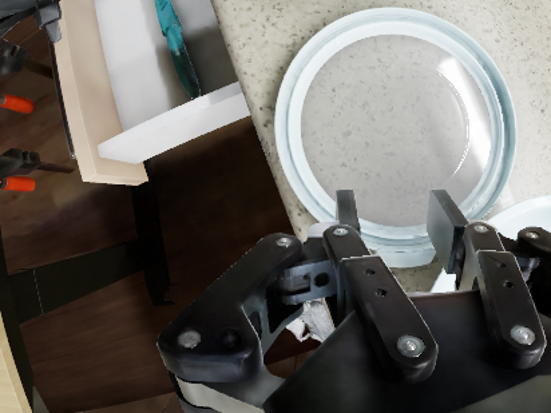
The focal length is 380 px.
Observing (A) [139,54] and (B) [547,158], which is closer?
(B) [547,158]

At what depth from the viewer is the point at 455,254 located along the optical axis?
129 millimetres

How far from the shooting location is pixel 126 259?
2.987 ft

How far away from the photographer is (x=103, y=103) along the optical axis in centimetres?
39.6

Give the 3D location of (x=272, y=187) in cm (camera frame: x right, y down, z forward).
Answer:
(-1.0, -5.6, 115.1)

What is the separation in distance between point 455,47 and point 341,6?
98mm

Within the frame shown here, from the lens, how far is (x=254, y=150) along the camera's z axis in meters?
1.152

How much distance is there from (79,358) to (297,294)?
145.3 centimetres

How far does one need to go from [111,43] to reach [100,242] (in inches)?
36.54

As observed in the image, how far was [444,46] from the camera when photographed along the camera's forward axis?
26.6cm

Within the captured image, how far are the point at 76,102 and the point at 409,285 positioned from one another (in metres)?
0.349

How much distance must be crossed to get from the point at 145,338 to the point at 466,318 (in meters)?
1.302

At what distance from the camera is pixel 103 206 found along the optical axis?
3.959ft

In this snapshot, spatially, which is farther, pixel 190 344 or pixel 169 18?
pixel 169 18

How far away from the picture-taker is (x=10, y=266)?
1259mm

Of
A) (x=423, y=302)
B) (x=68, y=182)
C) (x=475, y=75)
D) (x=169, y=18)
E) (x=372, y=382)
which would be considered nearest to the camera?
(x=372, y=382)

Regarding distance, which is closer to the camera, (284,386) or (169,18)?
(284,386)

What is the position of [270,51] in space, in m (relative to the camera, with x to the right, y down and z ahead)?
(-0.006, -0.121, 0.284)

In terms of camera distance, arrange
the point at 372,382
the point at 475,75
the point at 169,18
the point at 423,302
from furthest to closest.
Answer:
the point at 169,18 > the point at 475,75 > the point at 423,302 > the point at 372,382

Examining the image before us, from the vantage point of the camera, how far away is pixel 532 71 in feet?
0.864

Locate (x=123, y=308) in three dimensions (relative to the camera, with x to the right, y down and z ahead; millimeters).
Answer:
(-522, 344, 1213)

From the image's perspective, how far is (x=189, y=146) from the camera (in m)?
1.171

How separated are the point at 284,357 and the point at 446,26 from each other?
1111mm
